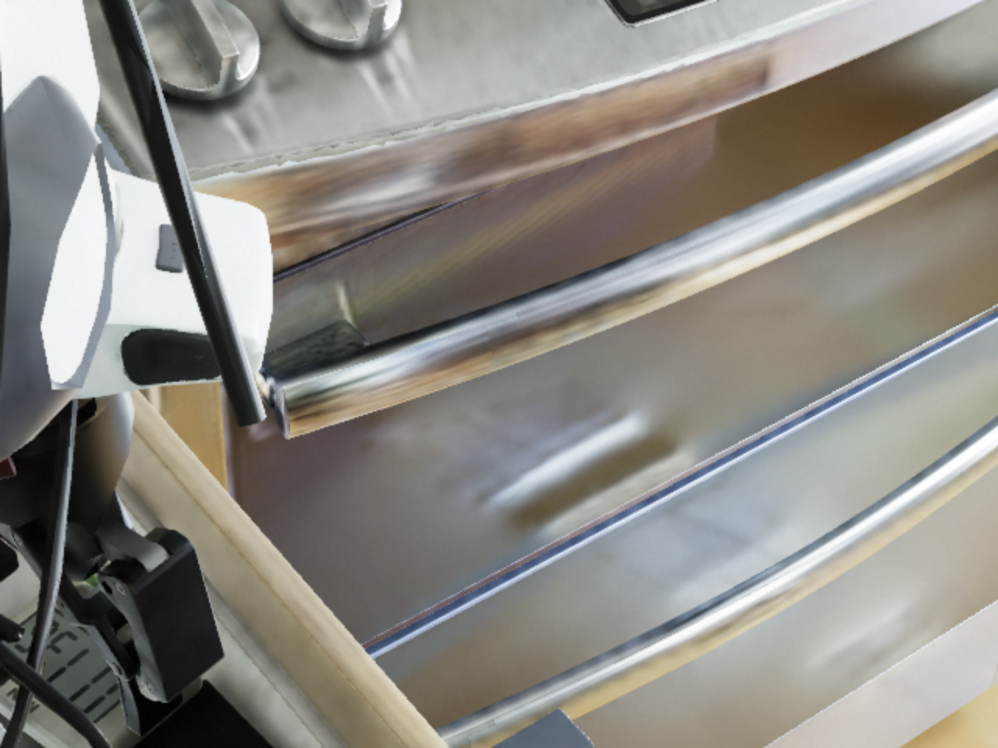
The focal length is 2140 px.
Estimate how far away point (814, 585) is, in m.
1.30
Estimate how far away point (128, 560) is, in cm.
70.8
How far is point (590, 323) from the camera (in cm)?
101.6
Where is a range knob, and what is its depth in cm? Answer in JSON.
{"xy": [189, 30], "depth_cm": 86.4}
